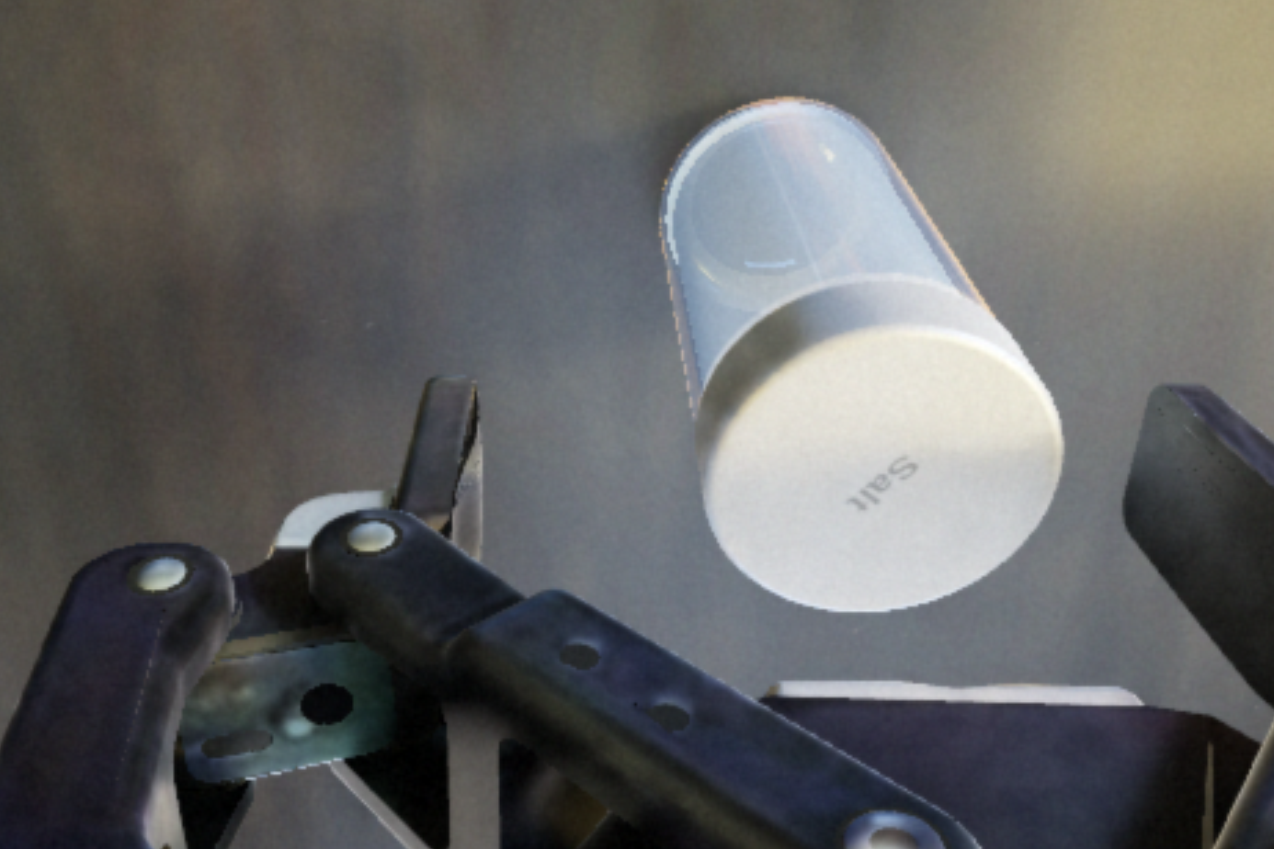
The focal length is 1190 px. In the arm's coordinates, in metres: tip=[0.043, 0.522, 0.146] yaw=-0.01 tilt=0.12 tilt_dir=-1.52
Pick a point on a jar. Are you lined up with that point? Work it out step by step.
Jar: pixel (795, 202)
Where the gripper would land: (736, 223)
Error right in the picture ≈ 0.000 m
Error up in the picture ≈ 0.024 m
Picture right, in the arm's axes = (cos(yaw), sin(yaw)) = (cos(-0.01), sin(-0.01)) = (1.000, -0.010)
Picture up, in the arm's axes = (-sin(yaw), cos(yaw)) = (0.010, 1.000)
Move = error right × picture right + error up × picture up = 0.000 × (1.000, -0.010) + 0.024 × (0.010, 1.000) = (0.000, 0.024) m
Goal = tip + move = (0.043, 0.522) + (0.000, 0.024) = (0.043, 0.546) m
Length of the move = √(0.000² + 0.024²) = 0.024 m
Lined up (within 0.02 m)? 0.024 ≥ 0.02, so no
